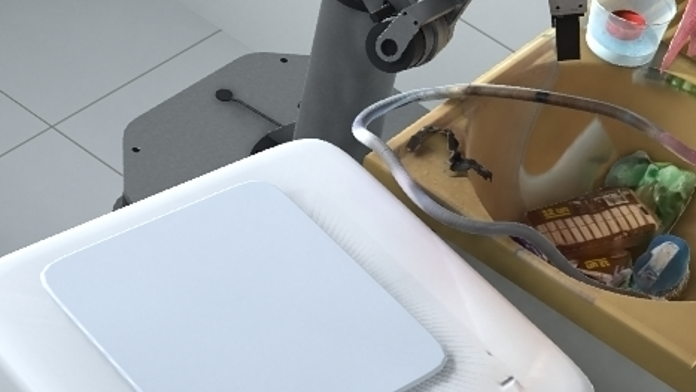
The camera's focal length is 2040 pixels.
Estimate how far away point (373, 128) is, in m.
3.02
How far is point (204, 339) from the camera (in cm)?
204.1
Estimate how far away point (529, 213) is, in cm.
257.1
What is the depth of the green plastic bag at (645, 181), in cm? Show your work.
Actual size ≈ 11.0 cm
Endpoints: (616, 162), (684, 208)
Size in pixels = sqrt((684 - 616)^2 + (208 - 162)^2) = 82 px
Depth = focal length * actual size / size in pixels = 2040 * 11.0 / 82 = 273.7 cm
